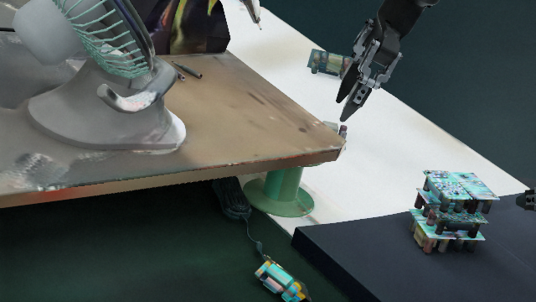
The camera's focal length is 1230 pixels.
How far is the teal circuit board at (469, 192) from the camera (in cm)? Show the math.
Real size ≈ 6.4 cm
Endpoints: (449, 171), (488, 211)
Apparent size = √((488 − 449)² + (211 − 171)²) = 56 px
Distance = focal length × real size / apparent size = 1230 × 6.4 / 56 = 140.6 cm
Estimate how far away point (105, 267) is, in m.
1.232
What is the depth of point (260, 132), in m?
1.387
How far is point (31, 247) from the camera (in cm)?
123.2
